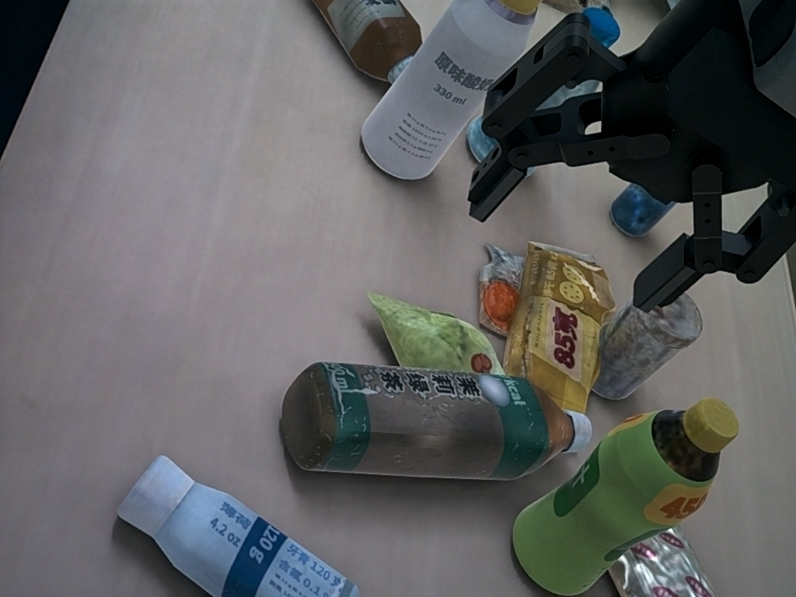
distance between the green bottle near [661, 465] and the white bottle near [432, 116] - 352 millimeters.
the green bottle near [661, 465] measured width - 60 millimeters.
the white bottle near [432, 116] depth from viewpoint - 998 millimeters.
